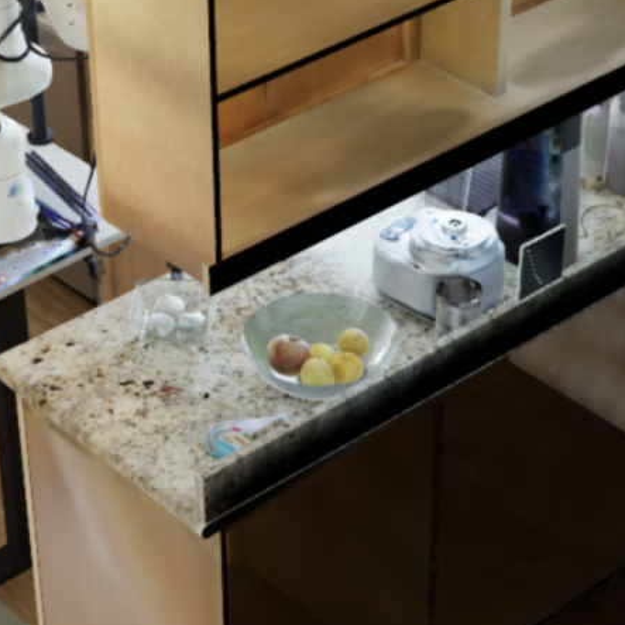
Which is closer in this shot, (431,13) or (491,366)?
(431,13)

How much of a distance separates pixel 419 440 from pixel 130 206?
0.866 meters

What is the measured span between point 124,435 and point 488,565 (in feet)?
3.972

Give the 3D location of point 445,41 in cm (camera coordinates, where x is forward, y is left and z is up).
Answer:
(411.3, -24.4, 49.8)

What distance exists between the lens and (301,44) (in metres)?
3.558

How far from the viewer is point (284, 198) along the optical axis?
149.17 inches

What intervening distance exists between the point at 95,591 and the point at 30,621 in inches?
26.07

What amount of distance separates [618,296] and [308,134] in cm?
146.1

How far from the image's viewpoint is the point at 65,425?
4123mm

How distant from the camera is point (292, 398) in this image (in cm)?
417.3

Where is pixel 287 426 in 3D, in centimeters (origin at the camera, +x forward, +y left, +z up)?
(393.7, 4.5, -20.1)

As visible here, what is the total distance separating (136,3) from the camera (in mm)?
3469

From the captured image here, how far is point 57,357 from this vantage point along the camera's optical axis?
4280 mm

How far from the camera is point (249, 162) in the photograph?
3883mm

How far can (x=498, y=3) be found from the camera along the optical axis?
12.999 feet

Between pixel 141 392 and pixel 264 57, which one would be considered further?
pixel 141 392

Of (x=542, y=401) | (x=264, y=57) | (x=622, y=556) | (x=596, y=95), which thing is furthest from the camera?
(x=542, y=401)
